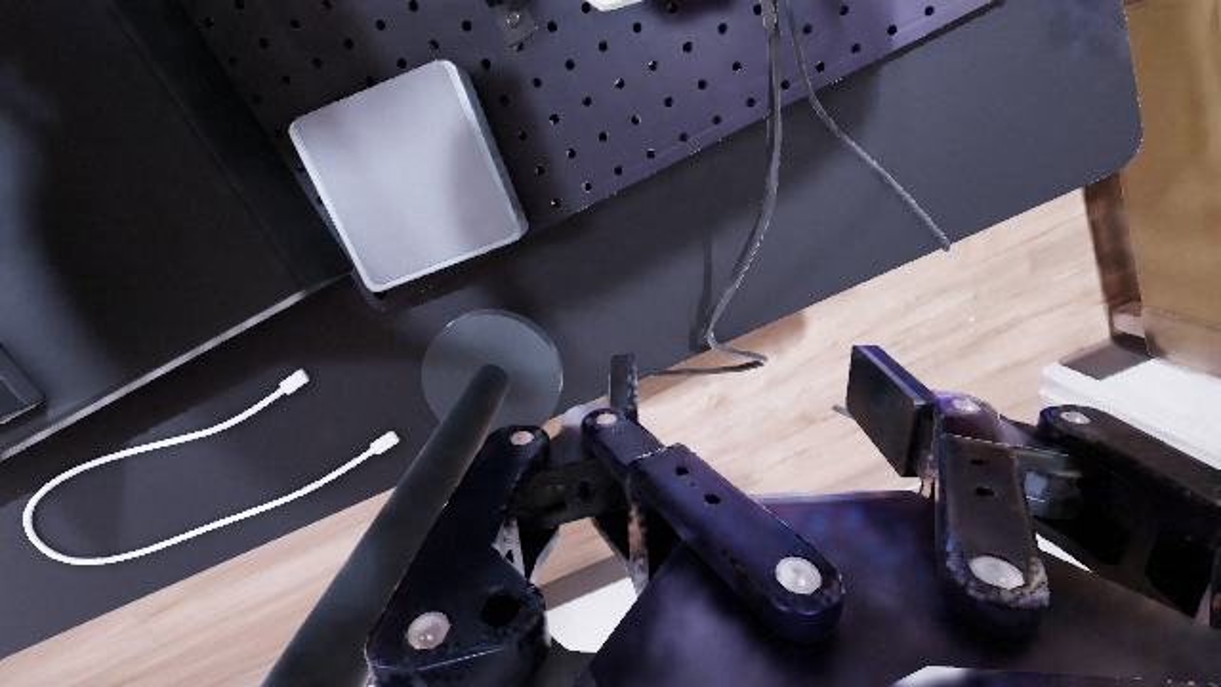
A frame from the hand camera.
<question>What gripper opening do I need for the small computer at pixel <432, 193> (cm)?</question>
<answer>11.9 cm.</answer>
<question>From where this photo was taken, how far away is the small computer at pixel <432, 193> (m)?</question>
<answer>0.357 m.</answer>
